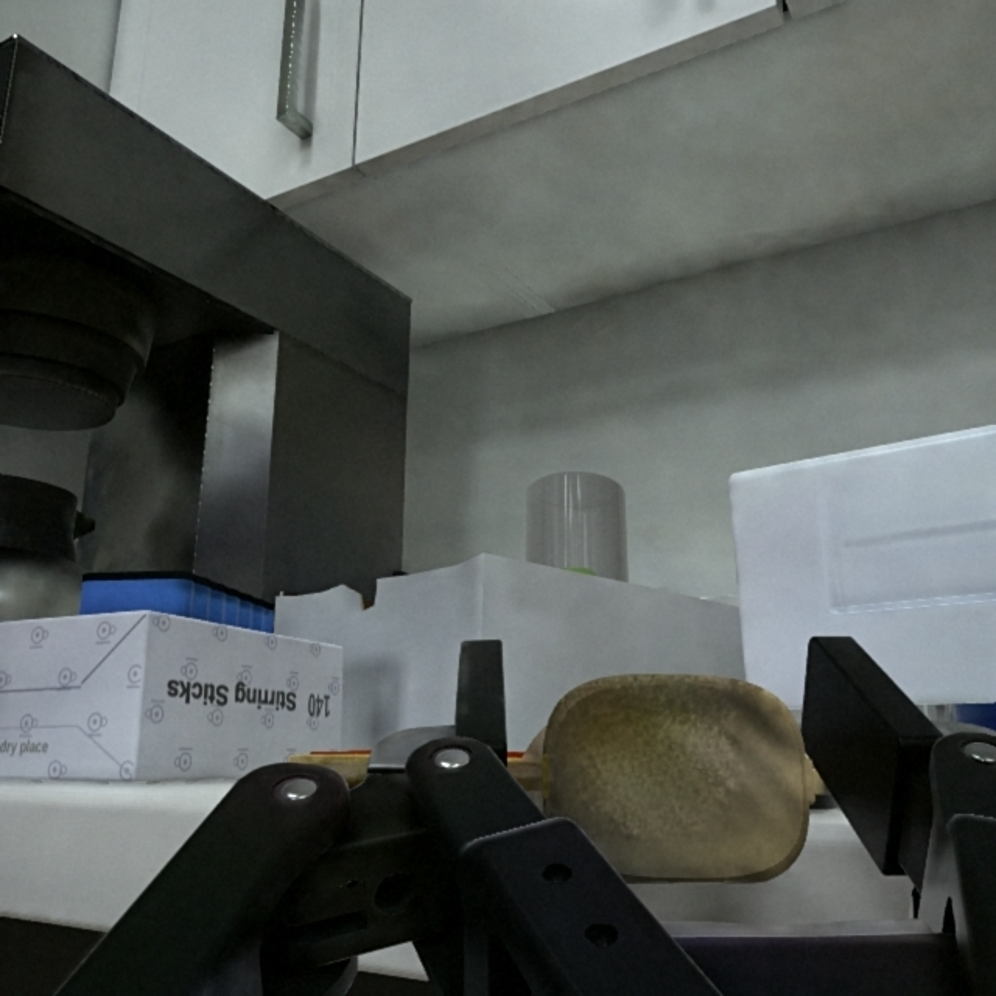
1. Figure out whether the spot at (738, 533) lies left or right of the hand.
right
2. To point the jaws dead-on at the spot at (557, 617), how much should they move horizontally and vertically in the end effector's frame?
0.6 in right, 5.6 in down
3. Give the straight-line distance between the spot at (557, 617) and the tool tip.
15.8 in
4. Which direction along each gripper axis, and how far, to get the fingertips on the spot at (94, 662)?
7.4 in left, 3.5 in down, 7.9 in forward
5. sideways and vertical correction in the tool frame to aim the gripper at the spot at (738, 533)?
3.1 in right, 1.7 in down
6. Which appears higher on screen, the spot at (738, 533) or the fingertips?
the spot at (738, 533)
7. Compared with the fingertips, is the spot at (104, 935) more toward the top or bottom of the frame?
bottom
